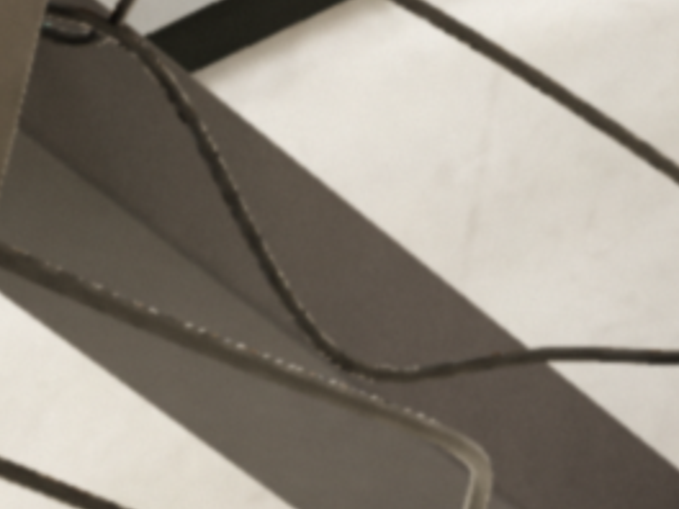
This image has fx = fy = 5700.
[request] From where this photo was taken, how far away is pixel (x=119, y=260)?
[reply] 5.6 feet.
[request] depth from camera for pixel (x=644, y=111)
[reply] 6.9 feet.
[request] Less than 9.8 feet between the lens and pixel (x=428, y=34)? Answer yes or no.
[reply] Yes.
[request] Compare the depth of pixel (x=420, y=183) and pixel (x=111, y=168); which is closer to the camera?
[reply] Pixel (x=111, y=168).
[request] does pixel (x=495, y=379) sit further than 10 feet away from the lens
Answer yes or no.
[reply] No.
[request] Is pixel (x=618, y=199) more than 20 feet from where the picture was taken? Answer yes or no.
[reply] No.
